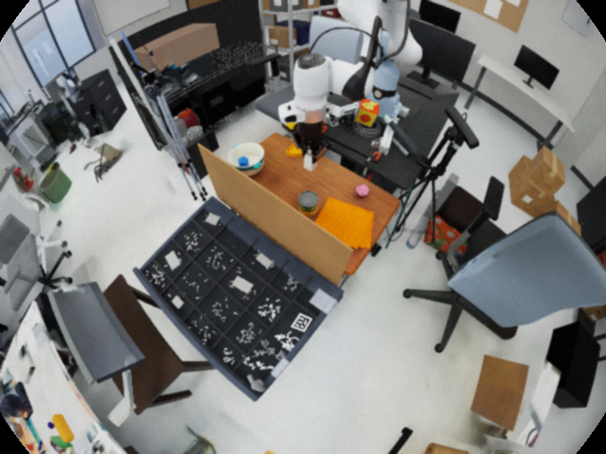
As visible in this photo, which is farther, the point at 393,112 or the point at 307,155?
the point at 393,112

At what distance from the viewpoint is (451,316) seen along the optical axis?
1205 millimetres

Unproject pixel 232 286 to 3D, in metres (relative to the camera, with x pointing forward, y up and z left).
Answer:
(0.764, -0.194, 0.231)

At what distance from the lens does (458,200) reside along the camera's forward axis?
1500 millimetres

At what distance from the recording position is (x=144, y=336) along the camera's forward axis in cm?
77.5

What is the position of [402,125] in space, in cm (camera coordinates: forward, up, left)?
(105.6, 49.6, -48.7)

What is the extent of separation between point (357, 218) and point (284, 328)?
1.359 feet

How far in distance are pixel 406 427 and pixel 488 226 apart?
1.221 meters

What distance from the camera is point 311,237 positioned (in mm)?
647

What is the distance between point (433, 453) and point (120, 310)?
176.8 centimetres

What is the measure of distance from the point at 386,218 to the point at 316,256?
27.7cm

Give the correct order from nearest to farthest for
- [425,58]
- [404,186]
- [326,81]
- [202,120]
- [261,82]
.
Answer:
1. [326,81]
2. [404,186]
3. [425,58]
4. [202,120]
5. [261,82]

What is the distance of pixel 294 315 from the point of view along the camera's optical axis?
726mm

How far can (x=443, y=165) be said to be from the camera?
800mm

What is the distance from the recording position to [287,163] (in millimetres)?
908

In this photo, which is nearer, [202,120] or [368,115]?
[368,115]

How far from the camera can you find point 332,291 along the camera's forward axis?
75.6cm

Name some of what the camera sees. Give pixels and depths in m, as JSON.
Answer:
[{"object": "colourful cube", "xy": [368, 107], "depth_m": 0.918}, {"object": "cardboard sheet", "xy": [287, 226], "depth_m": 0.702}]
